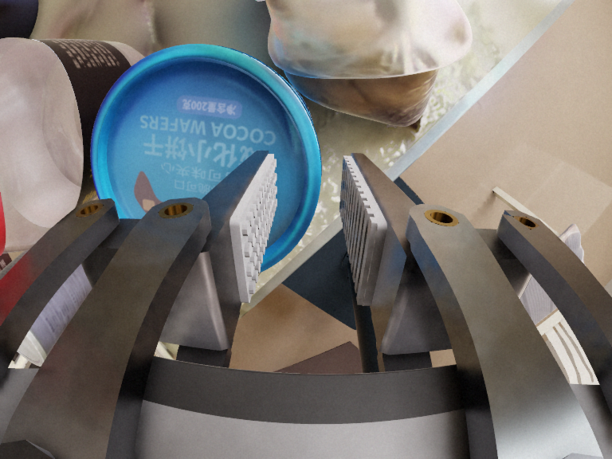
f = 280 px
(1) What distance is there between the surface at (323, 319) and the surface at (339, 262)? Report lengths in centimetres. Just the number.
Solution: 61.3
(2) What distance is there between the surface at (370, 440) and the surface at (284, 84)? Report lengths in centimetres. Just the number.
Solution: 10.6
(3) What distance is there between the surface at (138, 72) and the surface at (323, 297)? Report lengths in centimetres. Just the number.
Solution: 96.5
(4) Report the depth value at the surface at (323, 297). Report lengths in centimetres. Just the number.
Solution: 99.4
(5) When you look at this picture and think about how far things are from the camera, which would you say is nearer, the surface at (121, 197) or the surface at (138, 72)?
Solution: surface at (138, 72)
(6) Is the surface at (339, 262) further away from the camera than the surface at (323, 319)? Write 1 for yes and 0 for no.
Solution: 0
